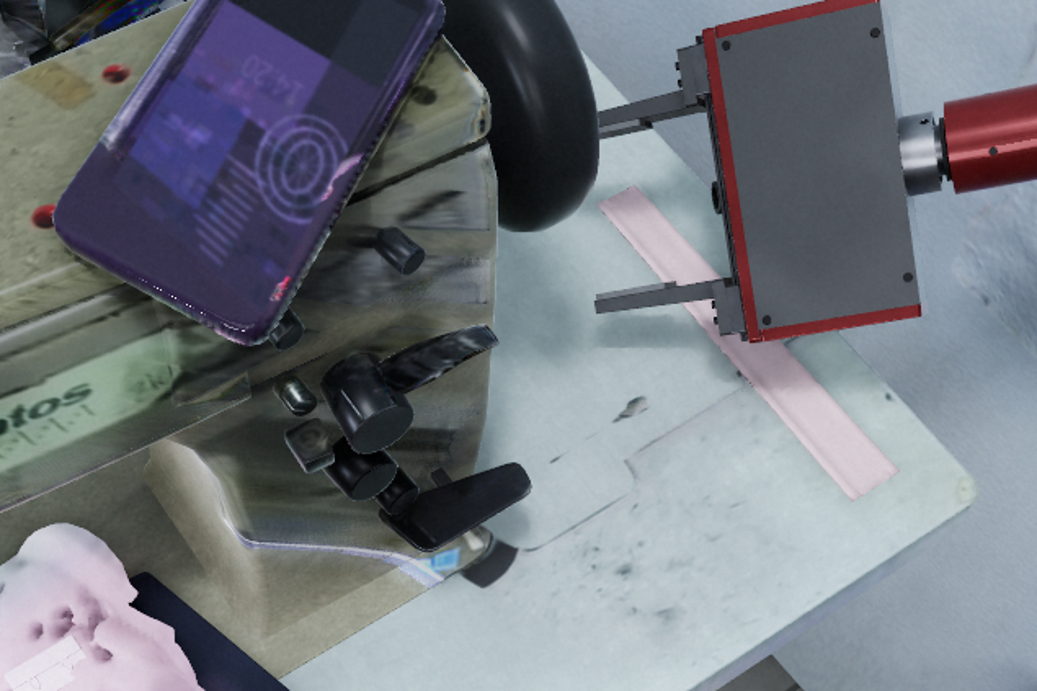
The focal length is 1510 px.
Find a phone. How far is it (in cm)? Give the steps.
Pixel: (320, 100)
Edge pixels: (150, 63), (359, 182)
Apparent size = sqrt((359 - 150)**2 + (182 - 63)**2) = 241 px
Real size ~ 8.3 cm
Distance = focal length * real size / apparent size = 1510 * 8.3 / 241 = 52.0 cm
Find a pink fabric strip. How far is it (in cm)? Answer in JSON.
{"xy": [789, 392], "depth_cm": 80.5}
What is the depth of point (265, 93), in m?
0.50
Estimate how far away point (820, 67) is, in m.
0.70
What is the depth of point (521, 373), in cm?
79.7
